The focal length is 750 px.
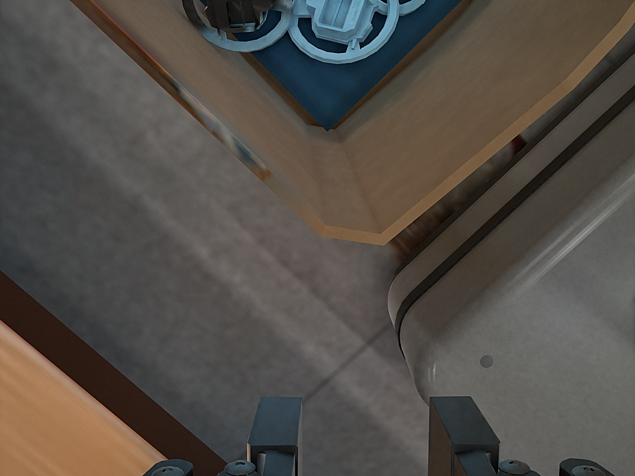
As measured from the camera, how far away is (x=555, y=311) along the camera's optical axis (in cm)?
65.1

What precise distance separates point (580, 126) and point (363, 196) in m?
0.31

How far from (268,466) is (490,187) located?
0.78 metres

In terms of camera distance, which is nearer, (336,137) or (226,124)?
(226,124)

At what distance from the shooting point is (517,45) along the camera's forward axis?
1.903ft

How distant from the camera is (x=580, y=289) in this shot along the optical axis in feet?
2.12

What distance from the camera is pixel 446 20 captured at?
0.85 m

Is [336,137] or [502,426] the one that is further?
[336,137]

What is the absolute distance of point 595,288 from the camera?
2.123 ft

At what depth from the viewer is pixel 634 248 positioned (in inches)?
25.15

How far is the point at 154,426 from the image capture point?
18.2 centimetres

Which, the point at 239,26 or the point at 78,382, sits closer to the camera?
the point at 78,382

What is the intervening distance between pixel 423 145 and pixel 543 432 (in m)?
0.30

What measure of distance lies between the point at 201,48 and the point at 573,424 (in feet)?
1.53

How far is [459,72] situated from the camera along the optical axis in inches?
25.85

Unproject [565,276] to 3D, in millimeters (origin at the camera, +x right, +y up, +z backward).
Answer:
(211, -33, -643)

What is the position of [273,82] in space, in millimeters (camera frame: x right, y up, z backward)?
(-51, 178, -860)
